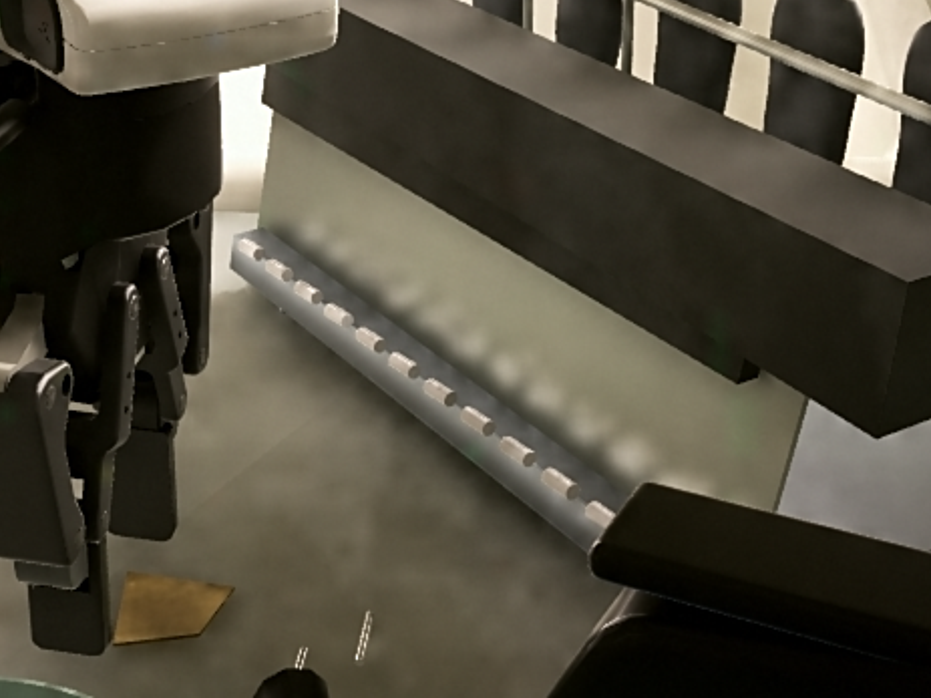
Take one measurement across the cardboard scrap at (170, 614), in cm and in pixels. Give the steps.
True size ≈ 2.8 cm
Opposite edges: (120, 608), (210, 620)
Size in pixels = √((210 - 120)² + (620 - 608)²) = 91 px
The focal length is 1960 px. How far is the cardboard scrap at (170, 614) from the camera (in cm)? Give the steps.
Distance = focal length × true size / size in pixels = 1960 × 2.8 / 91 = 60.3 cm
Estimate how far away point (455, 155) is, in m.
0.605
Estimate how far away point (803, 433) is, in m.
0.610
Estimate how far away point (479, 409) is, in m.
0.630
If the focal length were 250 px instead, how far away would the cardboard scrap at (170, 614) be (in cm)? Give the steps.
Distance = focal length × true size / size in pixels = 250 × 2.8 / 91 = 7.7 cm
